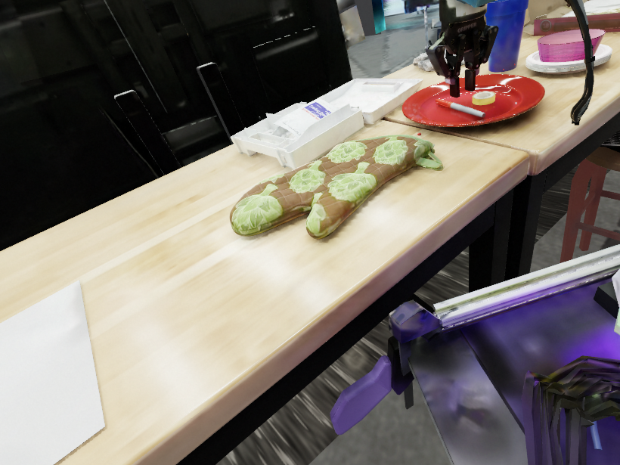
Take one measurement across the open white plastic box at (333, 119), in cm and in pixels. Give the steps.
Actual size: about 43.7 cm
Edges: (247, 154), (420, 85)
Size in the image = sqrt((420 - 247)^2 + (154 - 85)^2) = 186 px
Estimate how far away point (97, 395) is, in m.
0.31
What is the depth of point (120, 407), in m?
0.29
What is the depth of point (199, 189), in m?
0.63
